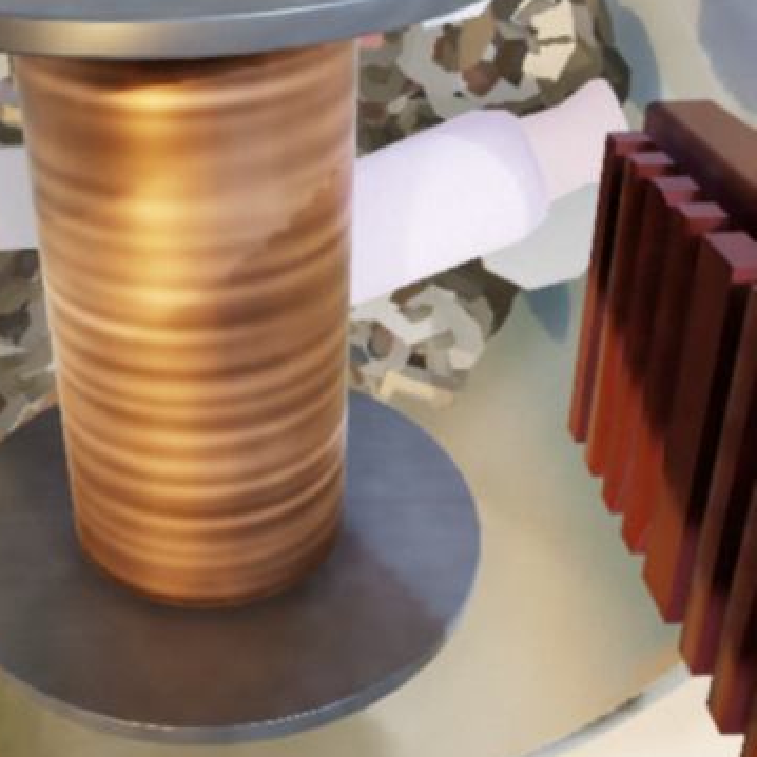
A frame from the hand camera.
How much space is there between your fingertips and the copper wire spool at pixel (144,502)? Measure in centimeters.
From the fingertips, the distance to the copper wire spool at pixel (144,502) comes to 3.7 centimeters.
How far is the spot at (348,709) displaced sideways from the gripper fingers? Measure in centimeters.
The side-to-side move that centers the gripper on the spot at (348,709) is 1.2 centimeters right.
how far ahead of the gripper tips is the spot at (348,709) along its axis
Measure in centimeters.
Measured along the approach axis, the fingertips are short of the spot at (348,709) by 1.0 centimeters.
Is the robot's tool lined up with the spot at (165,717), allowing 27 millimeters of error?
No
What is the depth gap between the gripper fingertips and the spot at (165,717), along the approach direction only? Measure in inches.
Ignoring sideways offset, the spot at (165,717) is ahead of the fingertips along the approach axis by 0.3 inches.
